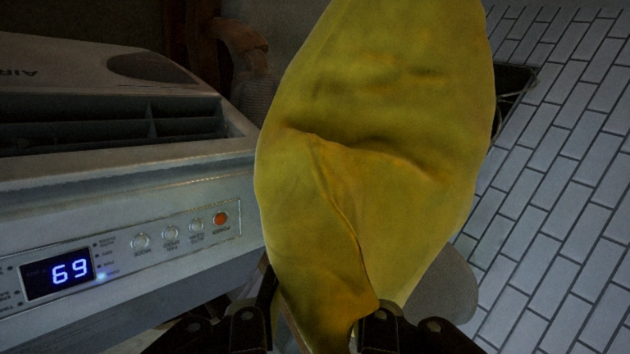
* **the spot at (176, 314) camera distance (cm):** 38.0
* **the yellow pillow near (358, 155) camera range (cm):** 17.9
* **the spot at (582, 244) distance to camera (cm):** 96.9
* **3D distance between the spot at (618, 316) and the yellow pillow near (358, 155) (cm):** 120.3
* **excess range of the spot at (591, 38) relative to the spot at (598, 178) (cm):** 17.6
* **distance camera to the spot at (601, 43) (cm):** 116.6
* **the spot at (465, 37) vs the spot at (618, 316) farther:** spot at (618, 316)
